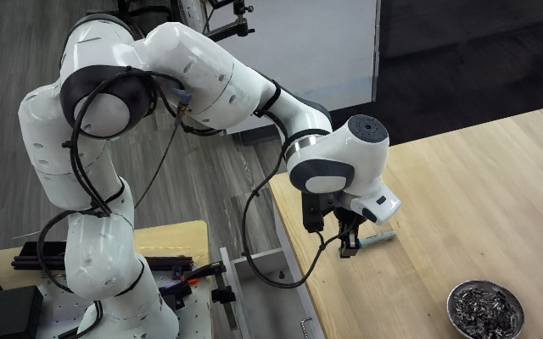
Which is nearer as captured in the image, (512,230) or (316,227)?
(316,227)

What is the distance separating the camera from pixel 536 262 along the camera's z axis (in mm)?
1207

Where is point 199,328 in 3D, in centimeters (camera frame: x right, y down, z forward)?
(-16.0, 35.4, 125.0)

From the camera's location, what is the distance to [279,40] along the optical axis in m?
2.512

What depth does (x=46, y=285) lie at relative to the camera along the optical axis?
1.372m

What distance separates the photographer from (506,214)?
130.9 cm

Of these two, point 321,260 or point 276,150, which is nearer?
point 321,260

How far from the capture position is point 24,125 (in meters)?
0.783

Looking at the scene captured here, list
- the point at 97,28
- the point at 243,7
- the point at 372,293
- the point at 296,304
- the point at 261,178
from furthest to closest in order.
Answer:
the point at 261,178
the point at 296,304
the point at 243,7
the point at 372,293
the point at 97,28

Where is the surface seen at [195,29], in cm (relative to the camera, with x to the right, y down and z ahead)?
(-38.8, -71.8, 287.2)

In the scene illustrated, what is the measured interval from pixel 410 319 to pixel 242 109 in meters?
0.595

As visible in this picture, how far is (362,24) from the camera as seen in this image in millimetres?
2571

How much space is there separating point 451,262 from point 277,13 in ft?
5.012

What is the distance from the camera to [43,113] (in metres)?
0.769

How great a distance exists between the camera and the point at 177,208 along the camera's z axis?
102.53 inches

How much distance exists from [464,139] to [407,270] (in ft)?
1.550

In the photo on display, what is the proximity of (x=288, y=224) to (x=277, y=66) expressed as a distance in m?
1.397
